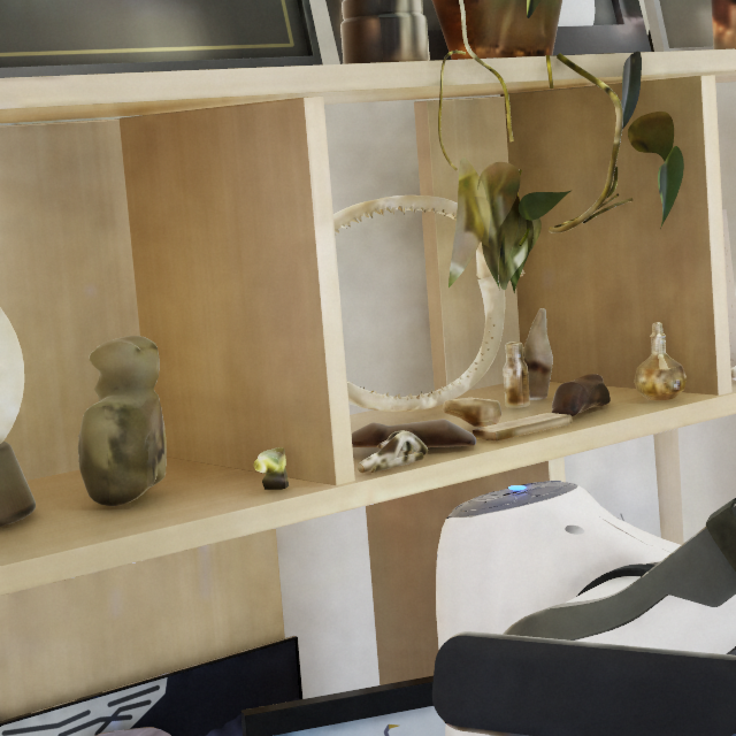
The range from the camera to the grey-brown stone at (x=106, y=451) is 3.6 ft.
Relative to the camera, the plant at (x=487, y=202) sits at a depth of 3.8 ft.
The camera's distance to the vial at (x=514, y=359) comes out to 4.6 ft.
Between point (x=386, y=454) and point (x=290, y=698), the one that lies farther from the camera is point (x=290, y=698).
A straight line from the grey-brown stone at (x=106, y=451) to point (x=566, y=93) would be 1.9 ft long.
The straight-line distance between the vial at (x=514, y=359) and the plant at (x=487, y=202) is 0.9 ft.
